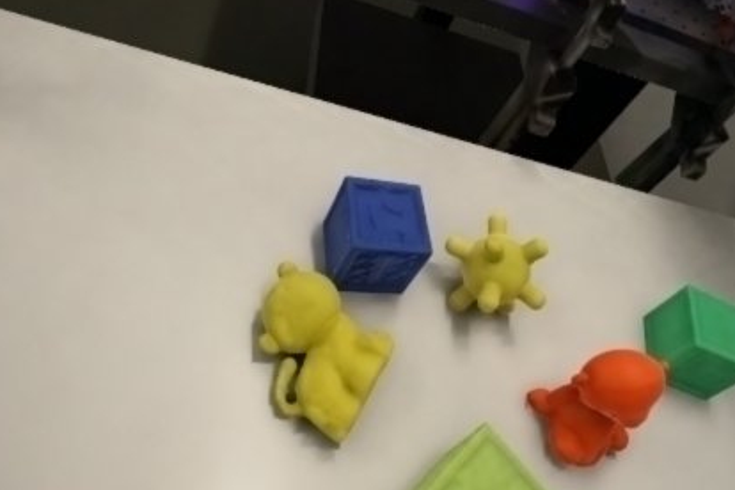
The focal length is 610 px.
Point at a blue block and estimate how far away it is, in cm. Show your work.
Location: (391, 231)
Opposite edges: (375, 292), (380, 181)
Span in pixels = √((380 − 375)² + (292 − 181)²) = 111 px
Actual span ≈ 7.4 cm
Distance from the camera = focal length × actual span / span in pixels = 610 × 7.4 / 111 = 40.7 cm
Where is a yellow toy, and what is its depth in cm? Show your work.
Location: (336, 339)
Opposite edges: (264, 324), (376, 382)
Span in pixels = √((376 − 264)² + (382 − 324)²) = 126 px
Actual span ≈ 7.0 cm
Distance from the camera = focal length × actual span / span in pixels = 610 × 7.0 / 126 = 33.9 cm
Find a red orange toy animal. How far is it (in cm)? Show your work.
Location: (574, 425)
Opposite edges: (550, 434), (668, 370)
Span in pixels = √((668 − 550)² + (434 − 370)²) = 134 px
Actual span ≈ 8.4 cm
Distance from the camera = focal length × actual span / span in pixels = 610 × 8.4 / 134 = 38.2 cm
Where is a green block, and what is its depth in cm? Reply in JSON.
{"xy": [696, 332], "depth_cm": 43.2}
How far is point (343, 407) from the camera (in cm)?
32.3
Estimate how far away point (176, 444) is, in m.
0.305
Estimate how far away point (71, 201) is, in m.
0.361
